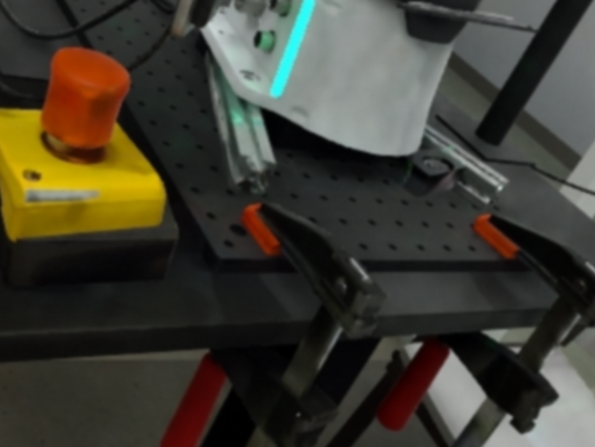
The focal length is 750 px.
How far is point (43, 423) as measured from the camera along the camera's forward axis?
4.192 ft

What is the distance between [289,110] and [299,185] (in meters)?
0.06

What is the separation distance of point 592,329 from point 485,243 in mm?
872

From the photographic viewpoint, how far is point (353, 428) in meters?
1.32

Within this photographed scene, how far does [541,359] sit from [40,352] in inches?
13.98

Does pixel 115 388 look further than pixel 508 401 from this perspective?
Yes

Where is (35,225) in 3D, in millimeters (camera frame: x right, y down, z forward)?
(-117, 1, 326)

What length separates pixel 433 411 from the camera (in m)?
1.08

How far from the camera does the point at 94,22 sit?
0.51 meters

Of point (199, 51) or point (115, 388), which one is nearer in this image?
point (199, 51)

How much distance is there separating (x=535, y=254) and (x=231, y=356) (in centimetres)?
22.6

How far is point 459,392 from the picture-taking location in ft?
3.68

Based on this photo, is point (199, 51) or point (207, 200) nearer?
point (207, 200)

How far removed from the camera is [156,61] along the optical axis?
59.2 centimetres

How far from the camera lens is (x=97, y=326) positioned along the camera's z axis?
1.133ft

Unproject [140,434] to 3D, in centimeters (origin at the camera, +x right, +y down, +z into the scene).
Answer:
(-28.4, 37.9, 135.1)

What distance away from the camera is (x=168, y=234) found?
37.4 centimetres
